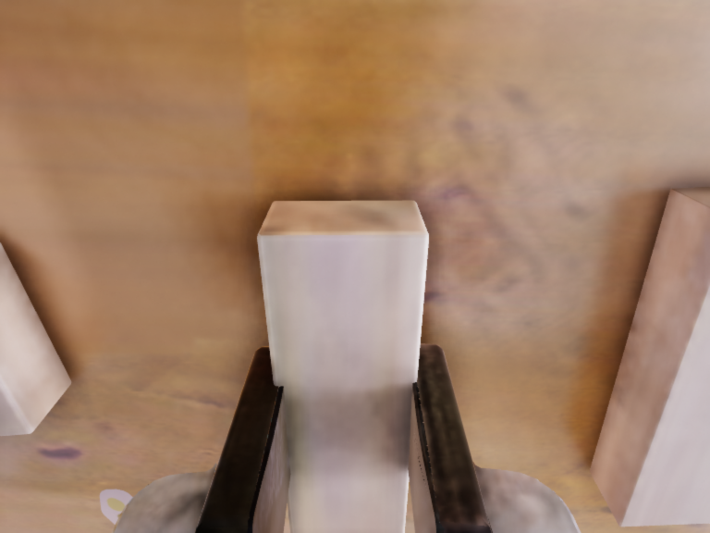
farther target (pixel column 475, row 323, the wooden block at column 347, row 270) - Pixel column 475, row 323.
farther target (pixel column 270, row 372, pixel column 28, row 438) - Pixel column 28, row 438.
pixel column 587, row 310 depth (from camera) - 3.6 inches.
the wooden block at column 347, row 270 ↔ pixel column 475, row 323 distance - 1.6 inches.
lens-to-pixel column 529, row 130 distance - 2.9 inches.
estimated 3D distance, pixel column 270, row 372 to pixel column 587, row 310 - 2.6 inches.
